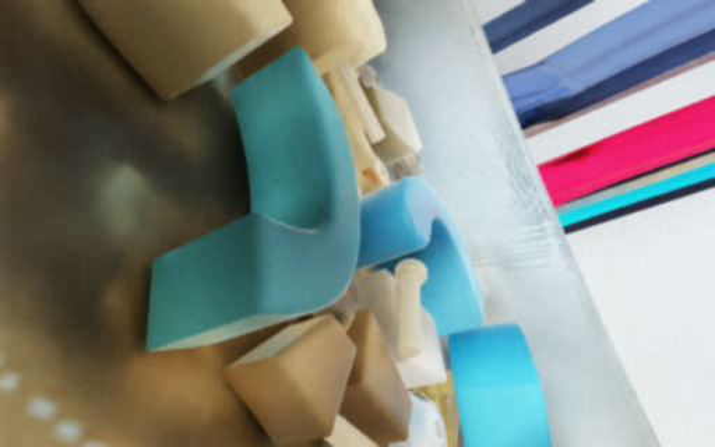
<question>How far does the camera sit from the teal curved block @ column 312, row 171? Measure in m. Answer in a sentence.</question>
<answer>It's about 0.051 metres away.</answer>
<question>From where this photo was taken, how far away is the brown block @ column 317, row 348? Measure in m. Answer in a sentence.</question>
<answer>It's 0.044 metres away.</answer>
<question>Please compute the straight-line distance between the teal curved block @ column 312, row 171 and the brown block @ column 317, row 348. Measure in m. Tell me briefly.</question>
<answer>About 0.022 metres.</answer>
